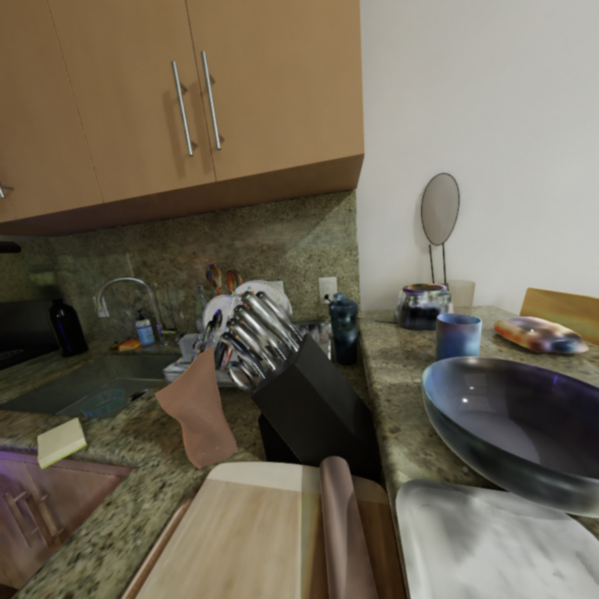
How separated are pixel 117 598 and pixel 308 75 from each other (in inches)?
36.81

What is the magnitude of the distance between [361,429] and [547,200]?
96.9 cm

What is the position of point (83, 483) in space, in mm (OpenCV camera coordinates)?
(-562, 477, 555)

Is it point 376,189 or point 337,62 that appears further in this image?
point 376,189

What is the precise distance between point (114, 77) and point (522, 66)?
118.3 cm

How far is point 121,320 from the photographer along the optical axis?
115.9 centimetres

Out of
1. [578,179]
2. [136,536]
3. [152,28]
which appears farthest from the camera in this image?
[578,179]

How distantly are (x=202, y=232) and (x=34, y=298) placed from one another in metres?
1.184

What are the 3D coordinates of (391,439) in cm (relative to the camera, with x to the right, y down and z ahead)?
(12.8, 19.6, 29.9)

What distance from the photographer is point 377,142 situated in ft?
2.504

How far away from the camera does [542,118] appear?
667 millimetres

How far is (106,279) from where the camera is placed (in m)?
1.114

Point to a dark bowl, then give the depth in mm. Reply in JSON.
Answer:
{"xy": [497, 438], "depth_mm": 279}

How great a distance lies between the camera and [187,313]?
106.6 centimetres

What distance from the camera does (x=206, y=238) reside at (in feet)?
3.128

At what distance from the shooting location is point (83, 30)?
563mm

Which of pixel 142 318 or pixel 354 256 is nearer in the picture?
pixel 354 256

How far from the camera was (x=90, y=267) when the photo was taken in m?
1.115

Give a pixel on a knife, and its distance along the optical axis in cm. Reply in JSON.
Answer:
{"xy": [248, 315], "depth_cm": 37.6}

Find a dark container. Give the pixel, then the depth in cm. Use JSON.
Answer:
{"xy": [348, 356], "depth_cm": 69.2}
